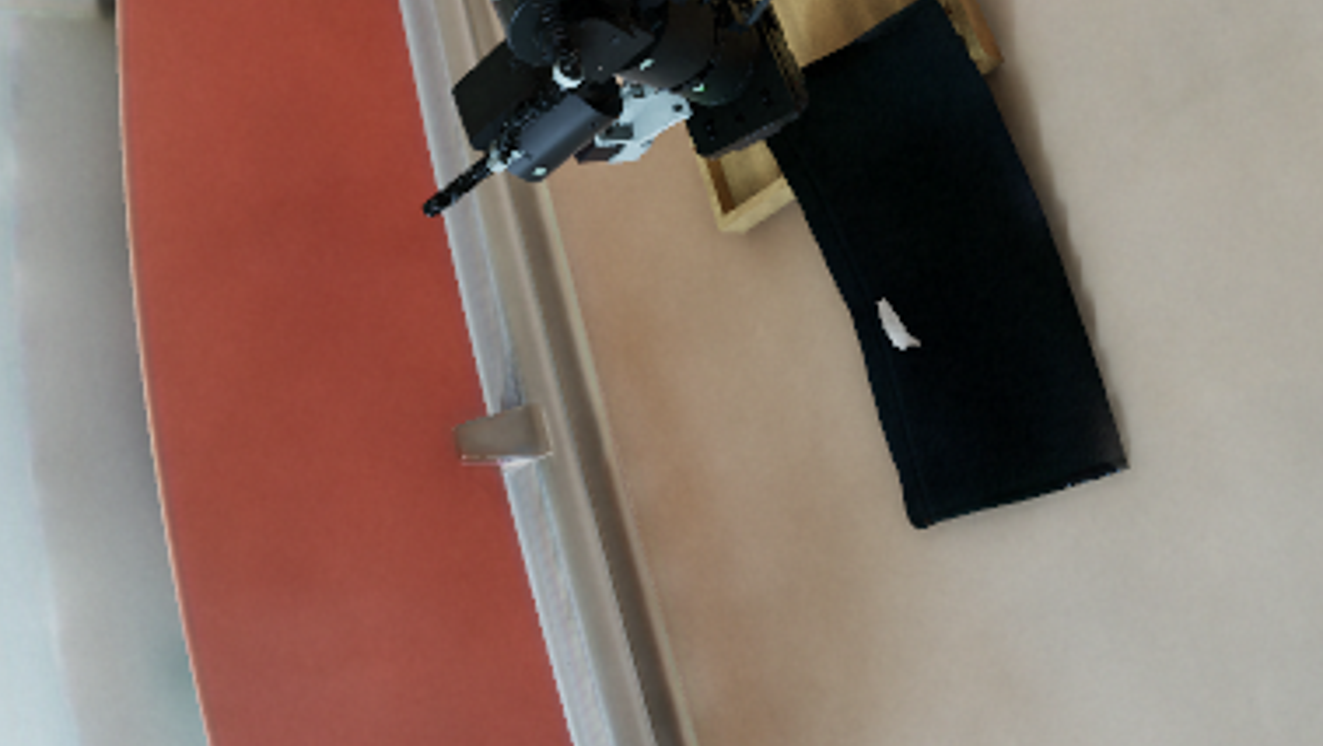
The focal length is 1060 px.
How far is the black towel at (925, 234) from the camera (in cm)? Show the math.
Real span ≈ 30.5 cm
Edges: (852, 42), (1027, 500)
Span in the image = √((1027 - 852)² + (500 - 42)²) = 490 px
Depth = focal length × real span / span in the image = 1060 × 30.5 / 490 = 66.0 cm
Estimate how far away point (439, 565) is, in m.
0.842
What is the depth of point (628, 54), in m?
0.472
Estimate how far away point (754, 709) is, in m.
0.789
